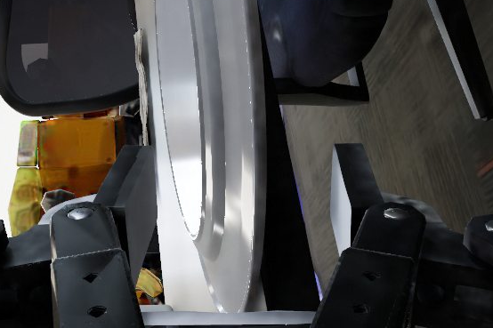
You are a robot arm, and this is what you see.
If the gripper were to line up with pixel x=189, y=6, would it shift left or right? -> left
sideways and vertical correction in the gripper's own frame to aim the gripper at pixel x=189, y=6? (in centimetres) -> left 1.7 and up 3.9
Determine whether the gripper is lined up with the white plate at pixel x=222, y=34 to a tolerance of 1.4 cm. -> Nope
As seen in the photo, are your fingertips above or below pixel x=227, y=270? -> Above
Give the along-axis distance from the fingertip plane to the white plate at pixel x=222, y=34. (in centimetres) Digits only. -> 2.5
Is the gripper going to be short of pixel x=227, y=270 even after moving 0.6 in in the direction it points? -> Yep
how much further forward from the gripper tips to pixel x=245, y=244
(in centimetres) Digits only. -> 1.3
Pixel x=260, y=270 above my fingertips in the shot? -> Nope
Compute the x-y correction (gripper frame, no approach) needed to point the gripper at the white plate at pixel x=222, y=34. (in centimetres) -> left 0.7 and up 3.4
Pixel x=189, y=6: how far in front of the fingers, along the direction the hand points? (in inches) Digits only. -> 1.6
